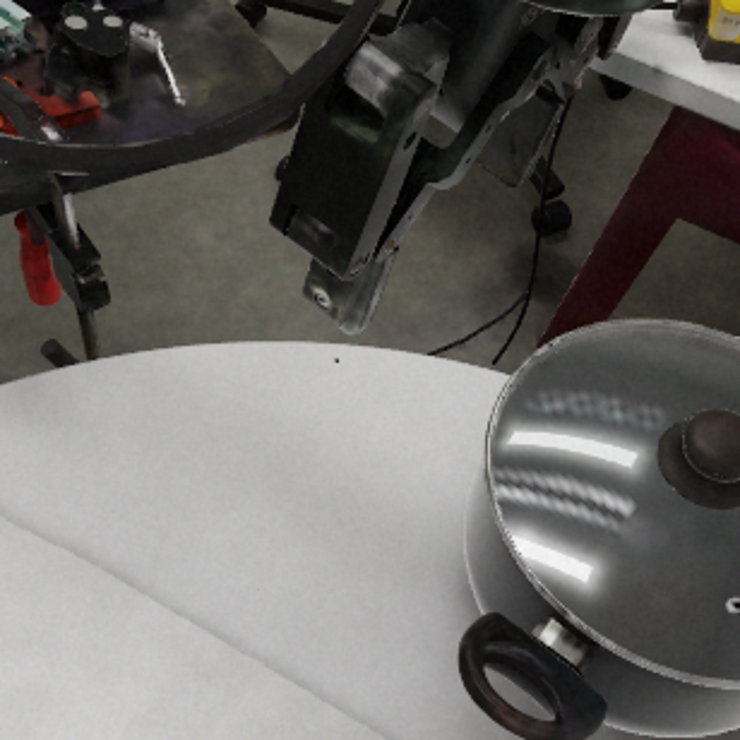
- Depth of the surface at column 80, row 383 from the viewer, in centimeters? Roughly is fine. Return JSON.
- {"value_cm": 76}
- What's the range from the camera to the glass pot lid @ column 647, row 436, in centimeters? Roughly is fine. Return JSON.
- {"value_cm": 63}
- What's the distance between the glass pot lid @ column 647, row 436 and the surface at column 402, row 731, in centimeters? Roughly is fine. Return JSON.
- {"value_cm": 22}
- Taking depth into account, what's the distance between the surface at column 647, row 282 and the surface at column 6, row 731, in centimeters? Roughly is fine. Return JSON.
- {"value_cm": 157}
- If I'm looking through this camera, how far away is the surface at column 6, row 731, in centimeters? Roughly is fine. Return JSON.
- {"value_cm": 60}
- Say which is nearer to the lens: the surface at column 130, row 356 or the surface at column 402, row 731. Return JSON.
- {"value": "surface at column 402, row 731"}
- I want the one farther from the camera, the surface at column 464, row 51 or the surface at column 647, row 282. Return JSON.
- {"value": "surface at column 647, row 282"}
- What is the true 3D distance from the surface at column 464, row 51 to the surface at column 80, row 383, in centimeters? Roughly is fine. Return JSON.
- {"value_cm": 54}
